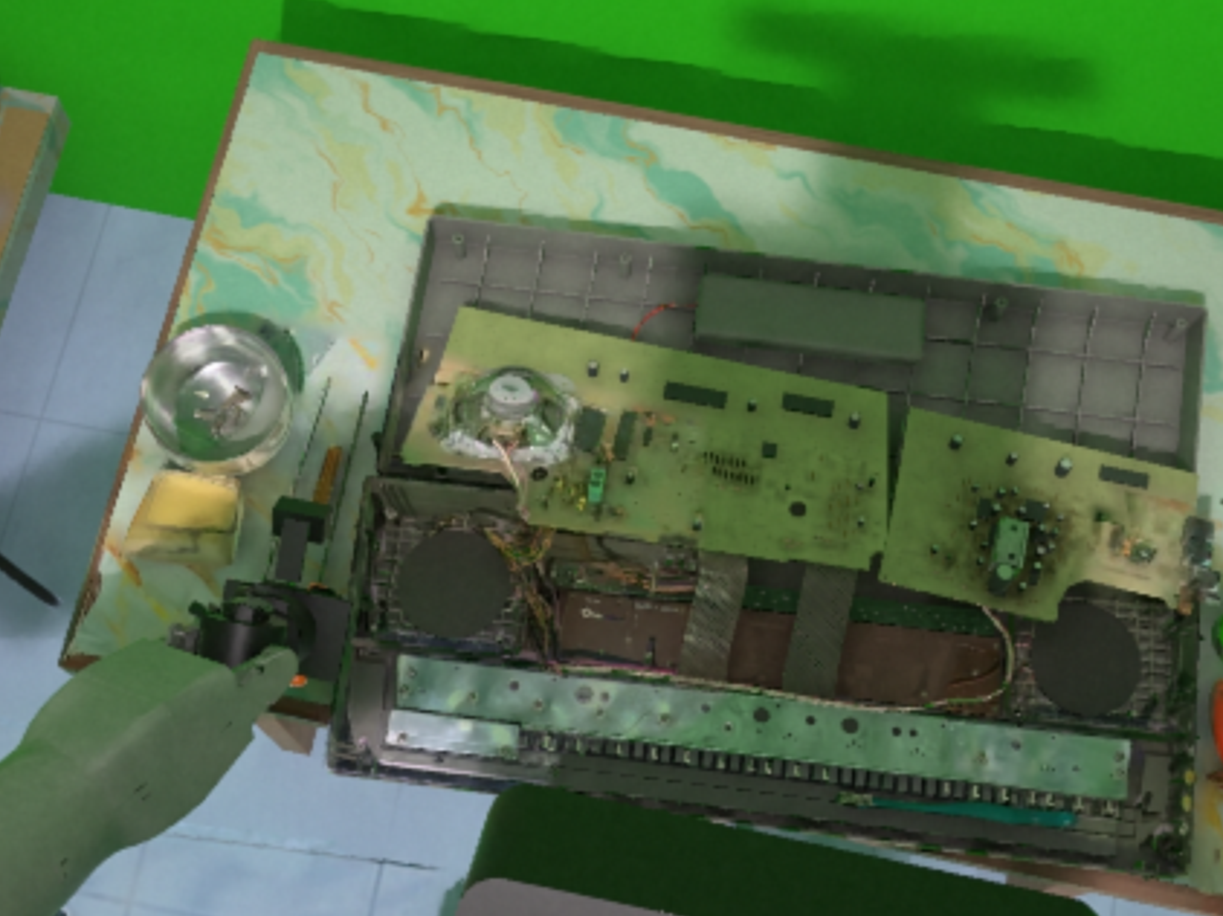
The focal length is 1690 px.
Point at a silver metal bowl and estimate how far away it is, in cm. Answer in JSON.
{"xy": [172, 413], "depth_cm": 149.1}
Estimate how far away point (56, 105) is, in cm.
220.2
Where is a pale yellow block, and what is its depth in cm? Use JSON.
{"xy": [198, 526], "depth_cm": 142.8}
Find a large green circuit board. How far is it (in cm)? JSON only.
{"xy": [740, 433], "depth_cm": 142.3}
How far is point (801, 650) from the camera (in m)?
1.373
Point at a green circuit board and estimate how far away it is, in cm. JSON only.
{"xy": [1018, 517], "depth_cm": 138.7}
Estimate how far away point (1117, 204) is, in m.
1.542
